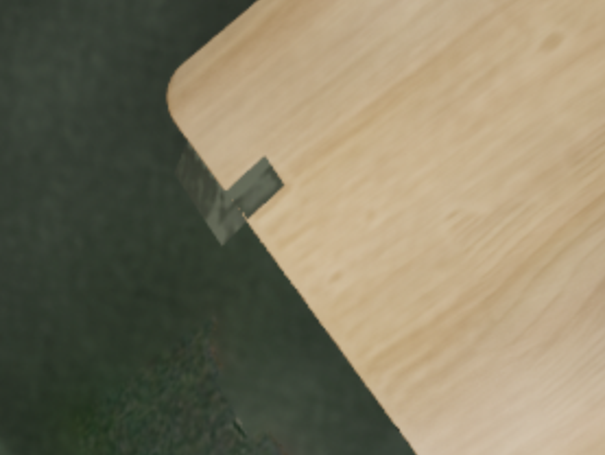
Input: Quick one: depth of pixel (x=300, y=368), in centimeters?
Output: 102 centimeters
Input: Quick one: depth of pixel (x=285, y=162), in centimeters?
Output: 38 centimeters
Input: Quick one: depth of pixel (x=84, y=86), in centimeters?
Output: 108 centimeters
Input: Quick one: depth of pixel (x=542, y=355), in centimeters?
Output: 35 centimeters
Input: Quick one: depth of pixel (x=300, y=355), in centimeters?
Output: 102 centimeters
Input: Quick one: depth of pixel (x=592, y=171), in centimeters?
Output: 34 centimeters
